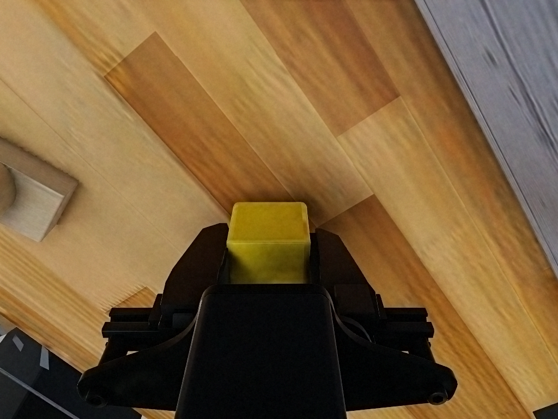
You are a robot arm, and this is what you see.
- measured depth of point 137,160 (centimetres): 18.5
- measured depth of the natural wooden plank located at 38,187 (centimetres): 17.5
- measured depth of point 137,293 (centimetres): 22.3
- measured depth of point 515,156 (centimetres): 14.7
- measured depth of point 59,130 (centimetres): 17.8
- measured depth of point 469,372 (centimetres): 25.0
